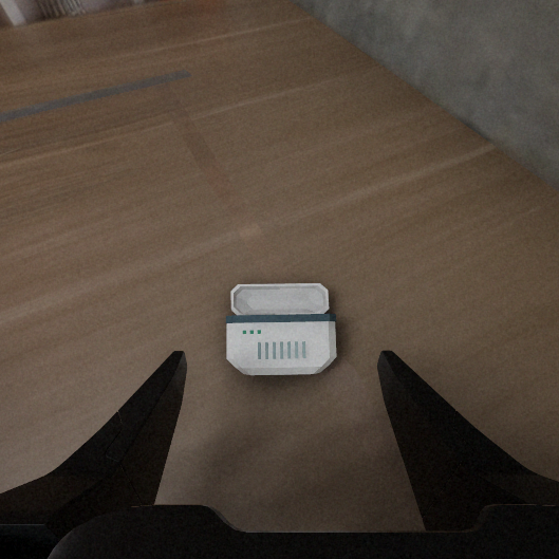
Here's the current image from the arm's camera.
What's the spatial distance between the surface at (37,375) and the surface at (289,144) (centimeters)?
~27.3 cm
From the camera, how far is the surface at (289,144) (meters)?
~0.313 m
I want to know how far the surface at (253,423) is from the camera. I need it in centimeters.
~17.1 cm
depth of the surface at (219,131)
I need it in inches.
~12.8 in
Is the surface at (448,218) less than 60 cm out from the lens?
yes
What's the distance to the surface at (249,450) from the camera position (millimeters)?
~164 mm
